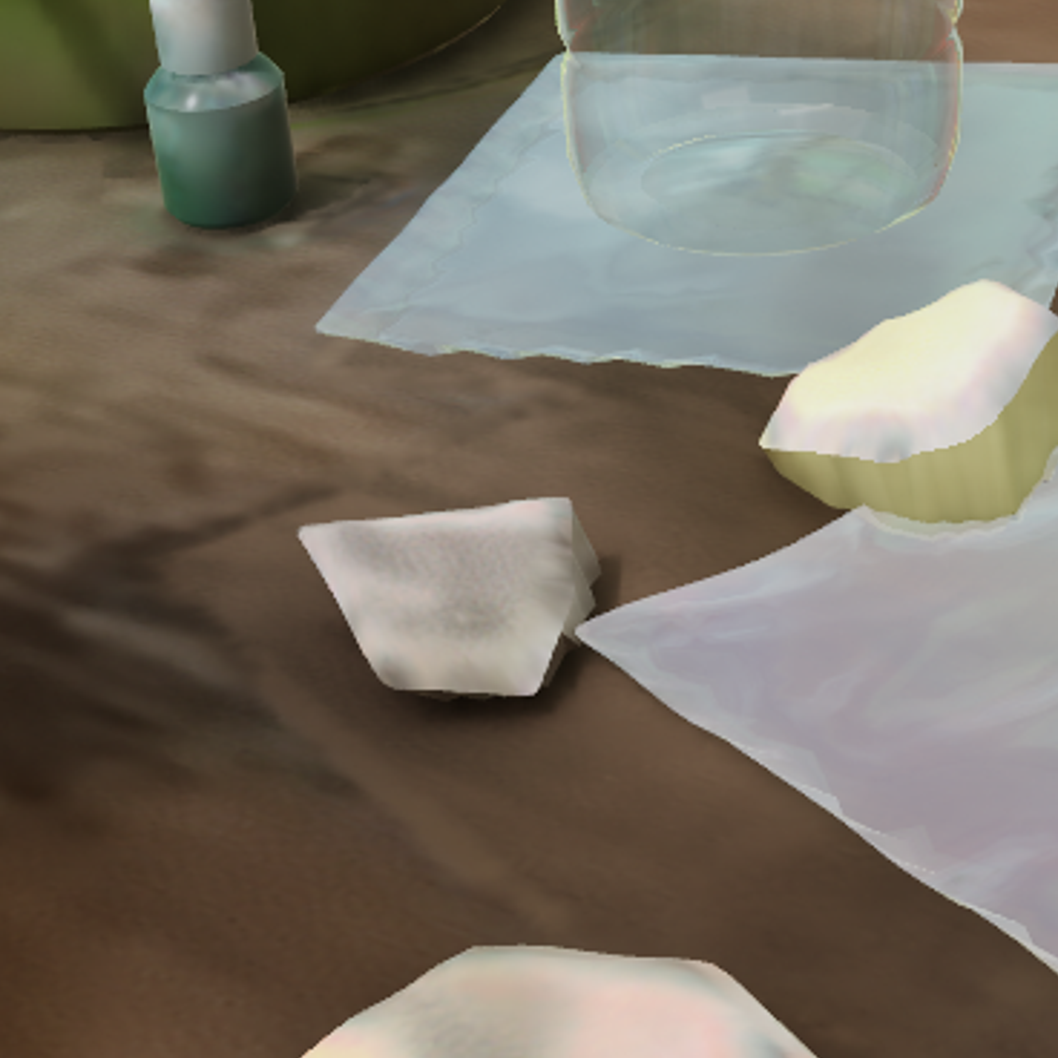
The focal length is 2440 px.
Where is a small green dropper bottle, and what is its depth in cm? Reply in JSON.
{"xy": [231, 142], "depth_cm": 41.5}
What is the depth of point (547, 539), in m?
0.31
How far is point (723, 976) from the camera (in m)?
0.23
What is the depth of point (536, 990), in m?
0.23
